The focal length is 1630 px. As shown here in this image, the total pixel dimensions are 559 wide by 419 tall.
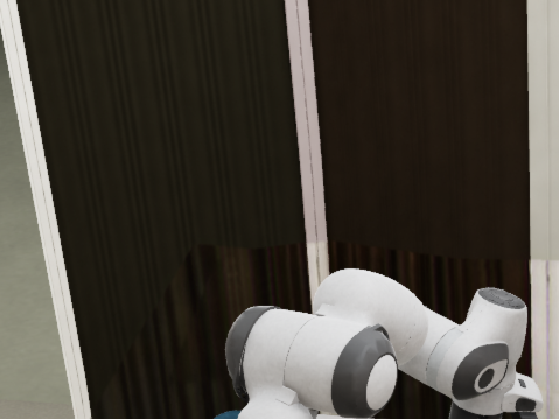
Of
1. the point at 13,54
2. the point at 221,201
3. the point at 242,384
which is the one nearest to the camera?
the point at 242,384

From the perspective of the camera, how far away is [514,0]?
2.81 meters

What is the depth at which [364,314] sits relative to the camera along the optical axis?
6.505ft

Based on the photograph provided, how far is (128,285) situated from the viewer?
316.8 cm

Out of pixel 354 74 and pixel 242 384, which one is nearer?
pixel 242 384

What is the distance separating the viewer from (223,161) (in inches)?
122.18

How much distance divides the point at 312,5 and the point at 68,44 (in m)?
0.45

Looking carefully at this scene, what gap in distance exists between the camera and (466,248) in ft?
10.14

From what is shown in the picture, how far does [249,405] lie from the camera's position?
1935mm

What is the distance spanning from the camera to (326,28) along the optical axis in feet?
9.87

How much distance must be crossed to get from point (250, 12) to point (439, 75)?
360 mm

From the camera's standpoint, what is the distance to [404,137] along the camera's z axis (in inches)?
119.71

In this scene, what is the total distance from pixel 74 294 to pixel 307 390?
130.3cm

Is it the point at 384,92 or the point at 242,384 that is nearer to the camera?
the point at 242,384

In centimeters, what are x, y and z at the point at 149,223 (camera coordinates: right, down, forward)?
(-24.8, 2.7, 311.9)

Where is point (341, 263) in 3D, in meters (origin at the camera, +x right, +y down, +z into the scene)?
(0.122, 0.107, 3.246)

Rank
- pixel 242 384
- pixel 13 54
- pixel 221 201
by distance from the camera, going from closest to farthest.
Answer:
pixel 242 384
pixel 13 54
pixel 221 201

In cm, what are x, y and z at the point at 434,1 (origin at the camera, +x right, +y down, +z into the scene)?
(26.9, -36.0, 287.9)

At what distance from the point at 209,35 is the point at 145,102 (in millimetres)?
170

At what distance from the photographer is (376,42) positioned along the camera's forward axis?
2.97 meters

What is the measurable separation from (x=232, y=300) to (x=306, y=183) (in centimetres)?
28.5

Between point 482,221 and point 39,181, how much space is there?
0.82 meters
